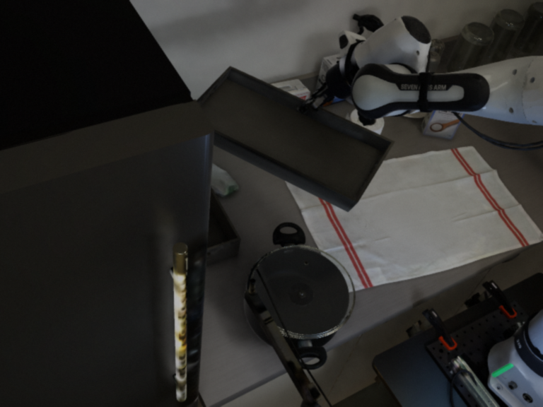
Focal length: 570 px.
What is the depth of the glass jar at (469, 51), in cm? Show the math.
Actual span ~ 10.8 cm
Edges: (455, 44), (483, 58)
Span in the image = sqrt((483 - 455)**2 + (58 - 44)**2) = 31 px
Distance = focal length * actual span / span in the image = 570 * 10.8 / 31 = 198.6 cm
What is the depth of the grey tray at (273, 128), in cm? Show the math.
Actual span ~ 44.3 cm
Edges: (203, 92), (373, 177)
Span in the image = sqrt((373 - 203)**2 + (177 - 92)**2) = 190 px
Distance = focal length * actual span / span in the image = 570 * 44.3 / 190 = 132.9 cm
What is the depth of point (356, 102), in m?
1.052
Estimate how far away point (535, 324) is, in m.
1.163
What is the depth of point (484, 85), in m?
0.914
